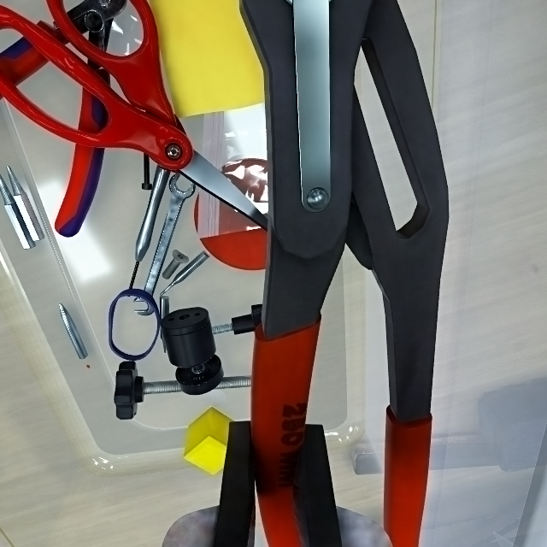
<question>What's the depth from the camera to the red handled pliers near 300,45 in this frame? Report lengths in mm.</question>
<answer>Approx. 60mm</answer>
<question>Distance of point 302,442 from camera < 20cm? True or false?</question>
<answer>True</answer>
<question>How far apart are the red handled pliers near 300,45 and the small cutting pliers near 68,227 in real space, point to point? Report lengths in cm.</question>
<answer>Approx. 17.9cm</answer>
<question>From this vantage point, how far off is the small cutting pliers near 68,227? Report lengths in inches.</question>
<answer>Approx. 7.9in</answer>
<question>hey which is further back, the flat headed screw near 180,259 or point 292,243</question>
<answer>The flat headed screw near 180,259</answer>
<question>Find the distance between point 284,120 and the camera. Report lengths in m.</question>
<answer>Approx. 0.066m</answer>
